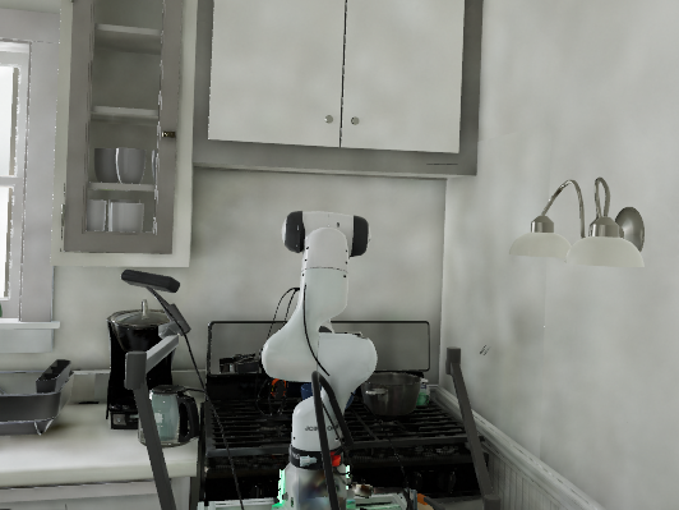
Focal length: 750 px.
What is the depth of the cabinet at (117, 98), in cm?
205.7
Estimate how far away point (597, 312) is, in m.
1.66
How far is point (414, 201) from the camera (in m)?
2.74
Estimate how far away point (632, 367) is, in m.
1.52
